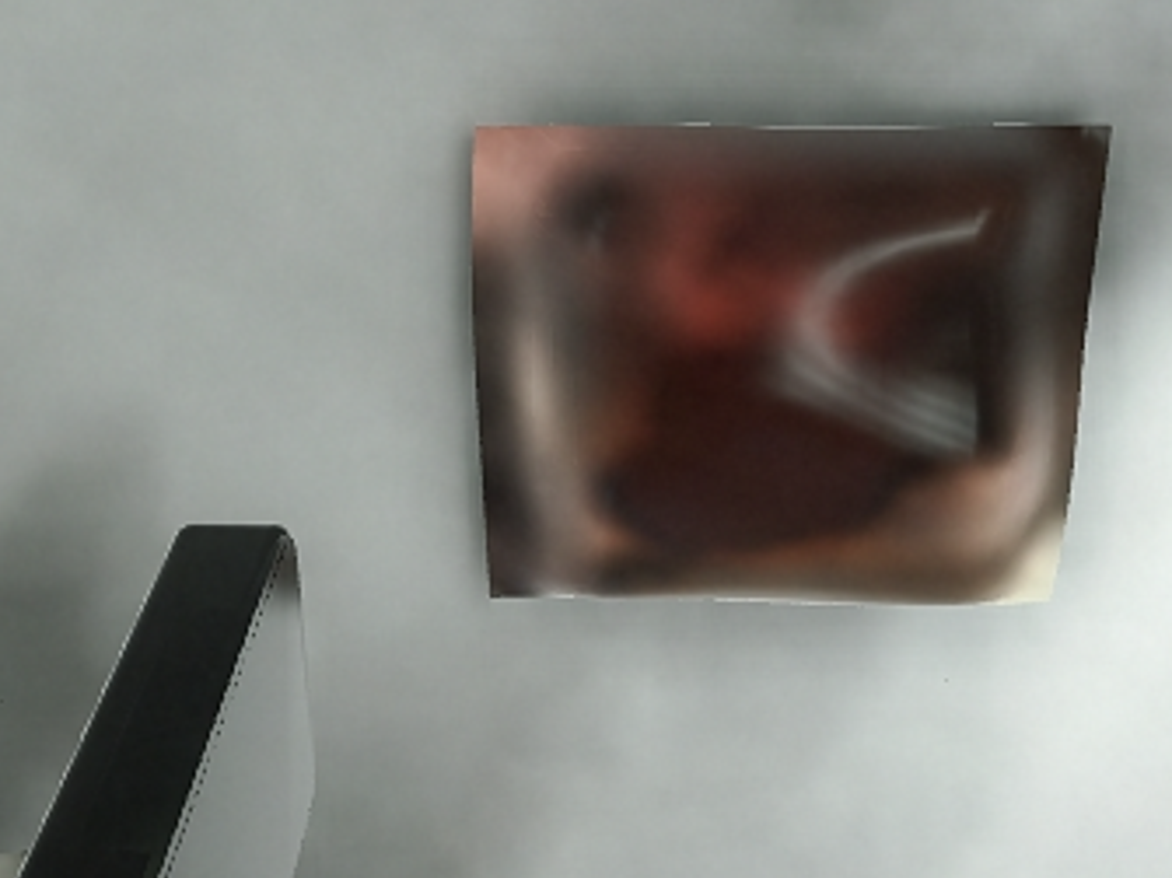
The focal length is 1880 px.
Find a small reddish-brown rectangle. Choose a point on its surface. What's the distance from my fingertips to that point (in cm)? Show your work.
Where the fingertips would meet: pixel (803, 596), depth ≈ 12.9 cm
Small reddish-brown rectangle: pixel (897, 299), depth ≈ 16.0 cm
Forward = object depth − fingertip depth = 16.0 − 12.9 = 3.1 cm
Right of the fingertips ≈ 1.0 cm
Down from the fingertips ≈ -1.9 cm
Straight-line distance = √(forward² + right² + down²) = √(3.1² + 1.0² + (-1.9)²) = 3.8 cm
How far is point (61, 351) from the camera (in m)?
0.178
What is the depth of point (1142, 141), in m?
0.173
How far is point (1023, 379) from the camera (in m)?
0.164
